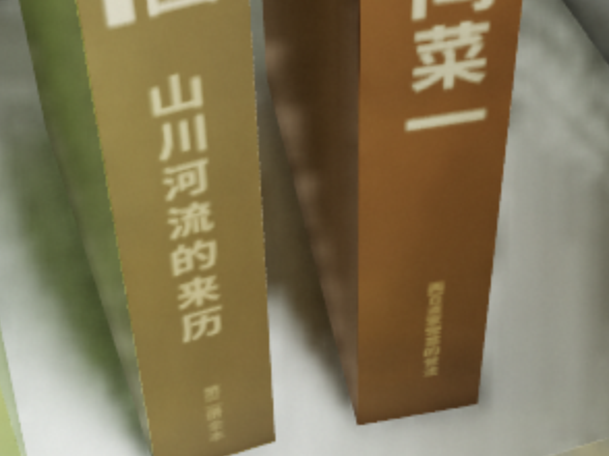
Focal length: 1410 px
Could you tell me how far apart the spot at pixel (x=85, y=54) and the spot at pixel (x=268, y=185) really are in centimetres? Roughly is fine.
22 cm
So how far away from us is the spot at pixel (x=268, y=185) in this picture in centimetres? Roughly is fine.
53 cm
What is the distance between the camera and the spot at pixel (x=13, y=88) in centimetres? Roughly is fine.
57 cm
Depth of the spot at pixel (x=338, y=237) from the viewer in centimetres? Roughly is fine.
43 cm
